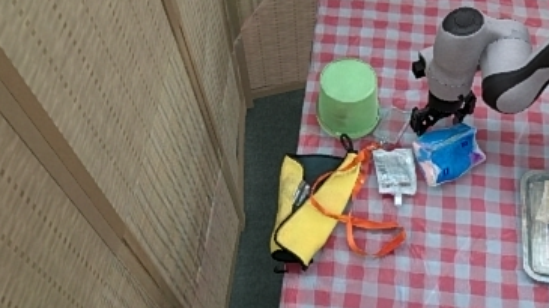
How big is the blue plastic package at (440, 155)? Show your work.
Physical span ≈ 13.1 cm
Edge pixels: (418, 163), (476, 144)
Span in the image = sqrt((476 - 418)^2 + (163 - 144)^2) = 61 px
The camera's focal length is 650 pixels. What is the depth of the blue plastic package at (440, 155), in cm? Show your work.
Depth = focal length * physical span / span in the image = 650 * 13.1 / 61 = 139.6 cm
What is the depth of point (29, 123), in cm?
80.7
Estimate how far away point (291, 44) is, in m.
2.19
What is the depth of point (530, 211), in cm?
135.3
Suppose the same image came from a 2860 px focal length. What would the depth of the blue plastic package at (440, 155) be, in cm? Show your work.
Depth = focal length * physical span / span in the image = 2860 * 13.1 / 61 = 614.2 cm
